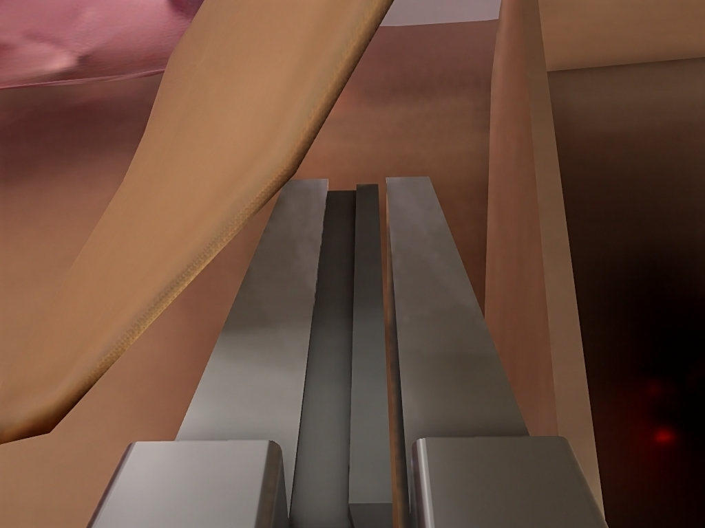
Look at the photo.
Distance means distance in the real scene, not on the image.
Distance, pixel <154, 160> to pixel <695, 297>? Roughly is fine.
~18 cm.
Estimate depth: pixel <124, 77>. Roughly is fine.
~32 cm.
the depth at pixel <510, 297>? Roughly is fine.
~15 cm.
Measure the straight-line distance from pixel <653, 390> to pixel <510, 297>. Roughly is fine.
~7 cm.
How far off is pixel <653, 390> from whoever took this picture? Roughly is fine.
~20 cm.
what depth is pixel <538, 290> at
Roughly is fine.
~11 cm.
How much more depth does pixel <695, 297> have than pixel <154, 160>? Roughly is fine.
~12 cm.
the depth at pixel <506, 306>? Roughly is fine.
~16 cm.
